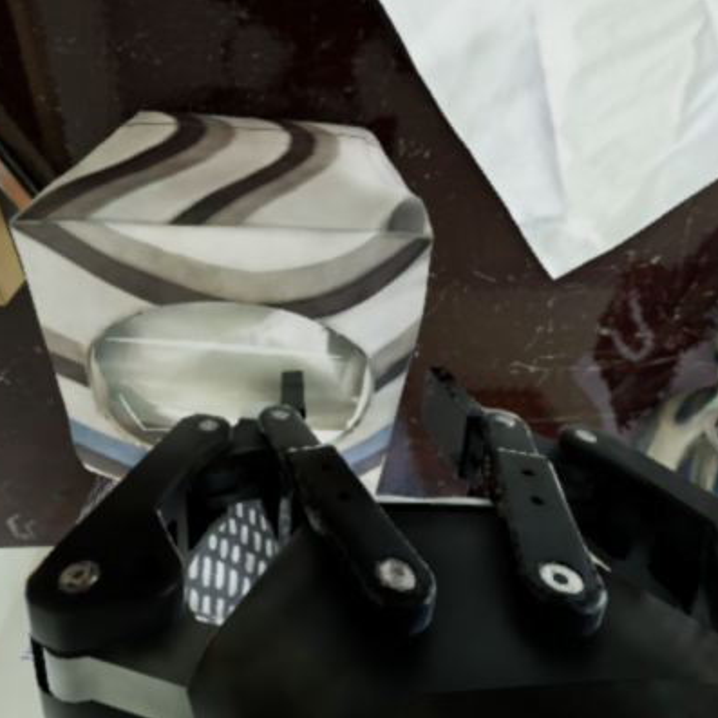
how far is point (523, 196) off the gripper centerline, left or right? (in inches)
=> Looks like 3.9 inches to the right.
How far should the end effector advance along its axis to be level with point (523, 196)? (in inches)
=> Roughly 3.6 inches ahead of the tips.
